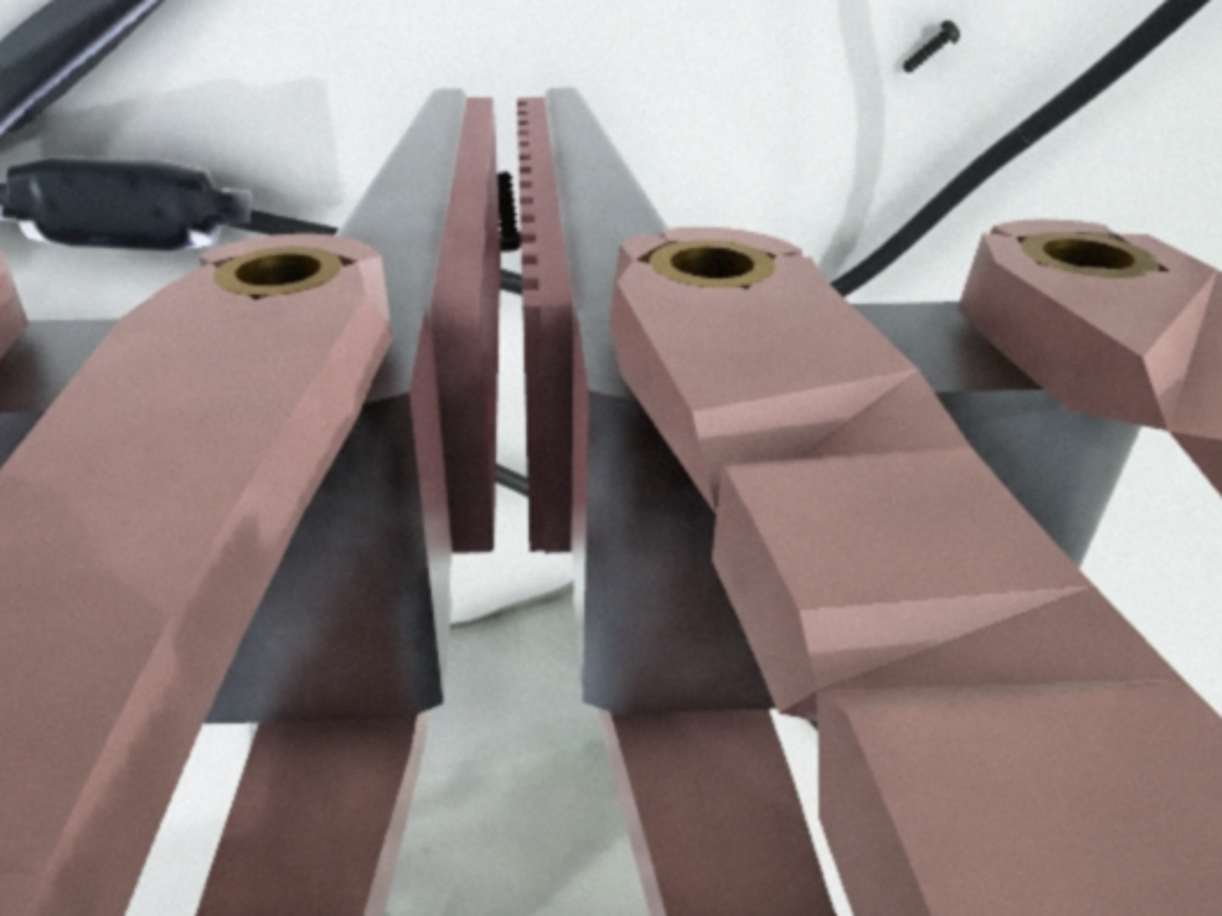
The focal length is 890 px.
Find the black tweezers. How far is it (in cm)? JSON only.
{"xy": [70, 33], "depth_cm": 13.4}
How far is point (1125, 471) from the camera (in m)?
0.193
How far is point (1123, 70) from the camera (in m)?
0.116
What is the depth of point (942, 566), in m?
0.025
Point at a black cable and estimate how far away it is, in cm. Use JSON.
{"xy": [110, 205], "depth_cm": 14.4}
